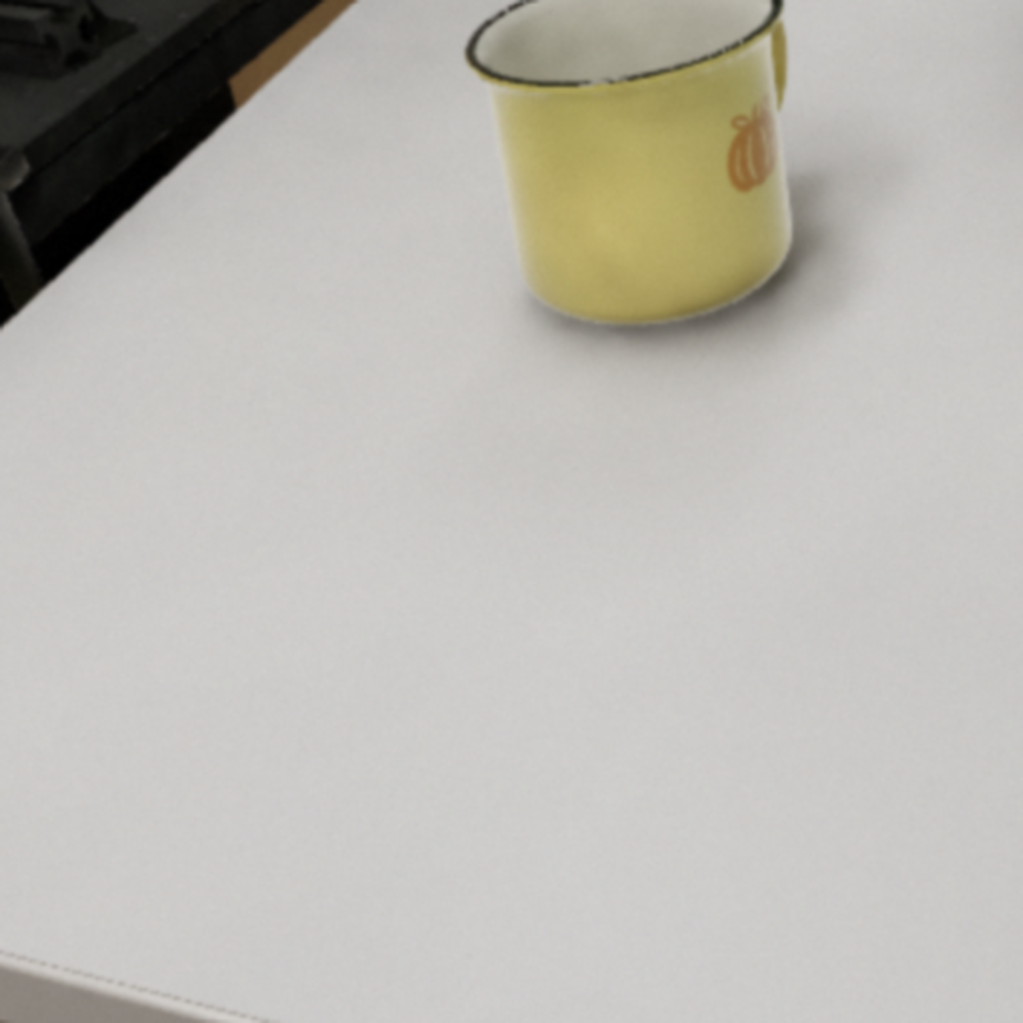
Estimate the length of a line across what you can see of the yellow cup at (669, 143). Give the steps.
Physical span ~ 8.5 cm
Opposite edges: (500, 159), (780, 133)
Apparent span = sqrt((780 - 500)**2 + (159 - 133)**2) = 281 px
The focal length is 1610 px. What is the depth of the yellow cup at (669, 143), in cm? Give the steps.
Depth = focal length * physical span / apparent span = 1610 * 8.5 / 281 = 48.7 cm
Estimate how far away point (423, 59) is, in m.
0.76
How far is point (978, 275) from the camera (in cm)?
48.8
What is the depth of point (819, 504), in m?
0.41
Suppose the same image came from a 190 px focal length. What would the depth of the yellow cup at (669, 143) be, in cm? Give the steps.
Depth = focal length * physical span / apparent span = 190 * 8.5 / 281 = 5.7 cm
